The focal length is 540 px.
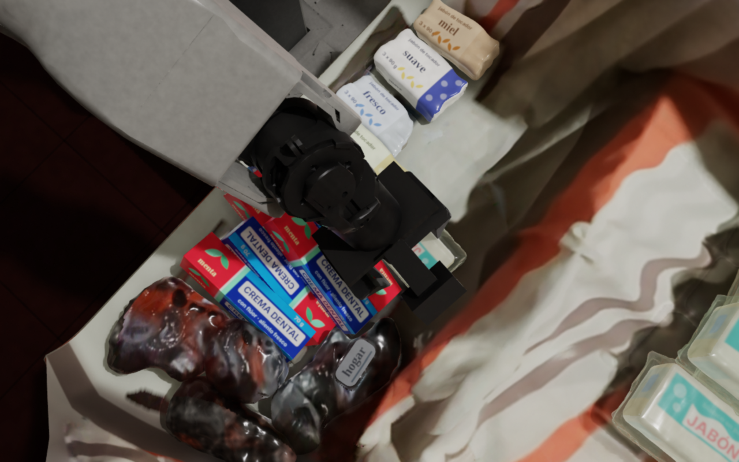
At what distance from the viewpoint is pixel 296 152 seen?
331 millimetres

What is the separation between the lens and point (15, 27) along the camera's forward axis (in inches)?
10.84

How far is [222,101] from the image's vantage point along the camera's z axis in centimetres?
30.9

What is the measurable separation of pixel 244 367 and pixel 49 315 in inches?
32.55

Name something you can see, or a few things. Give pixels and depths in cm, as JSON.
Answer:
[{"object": "toothpaste carton", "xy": [281, 271], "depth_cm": 53.9}, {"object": "beige soap pack", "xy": [472, 49], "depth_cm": 57.2}]

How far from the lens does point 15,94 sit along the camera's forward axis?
1198mm

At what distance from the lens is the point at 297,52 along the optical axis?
958 mm

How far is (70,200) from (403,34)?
2.945 ft

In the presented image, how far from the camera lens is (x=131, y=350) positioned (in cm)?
51.0

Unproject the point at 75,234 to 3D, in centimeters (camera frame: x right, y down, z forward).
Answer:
(-62.4, 0.7, 114.6)

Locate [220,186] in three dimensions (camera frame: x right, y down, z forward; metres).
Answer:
(-0.096, -0.028, 0.349)

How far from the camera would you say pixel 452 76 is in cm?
58.2

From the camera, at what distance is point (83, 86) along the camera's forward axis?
287mm

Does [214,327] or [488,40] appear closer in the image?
[214,327]

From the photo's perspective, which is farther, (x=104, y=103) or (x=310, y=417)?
(x=310, y=417)

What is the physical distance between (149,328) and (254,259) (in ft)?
0.385

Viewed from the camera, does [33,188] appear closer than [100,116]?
No

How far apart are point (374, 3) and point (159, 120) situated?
0.763 meters
